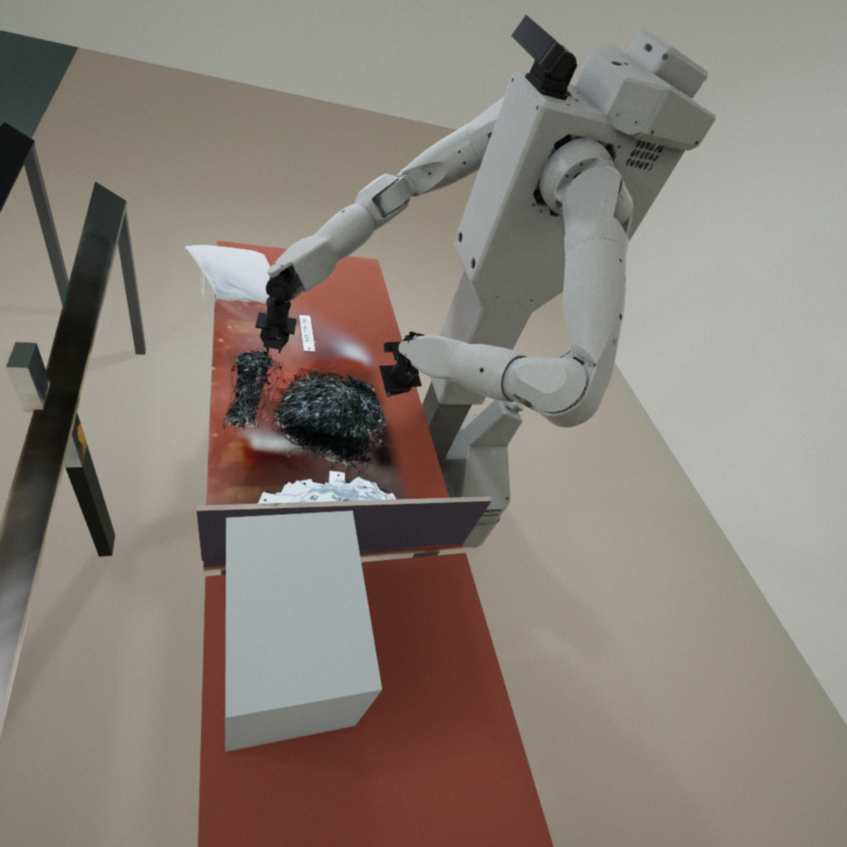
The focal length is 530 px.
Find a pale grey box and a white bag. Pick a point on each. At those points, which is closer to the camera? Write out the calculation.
Pale grey box: pixel (318, 629), depth: about 86.1 cm
White bag: pixel (243, 273), depth: about 171.4 cm
Depths: 86.1 < 171.4
Closer: pale grey box
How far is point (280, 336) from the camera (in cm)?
142.9
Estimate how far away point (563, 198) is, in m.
1.09
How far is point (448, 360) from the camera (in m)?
1.13
